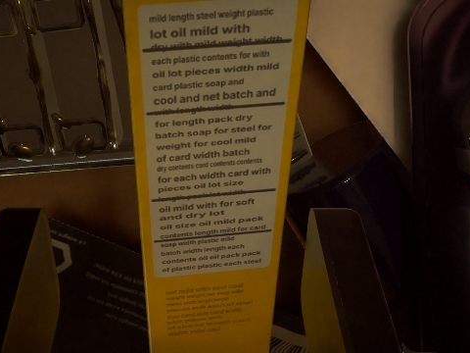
finger-to-spot at [277, 52] gap: 3.5 centimetres
gripper lateral delta to the spot at [468, 271]: 5.9 centimetres to the right
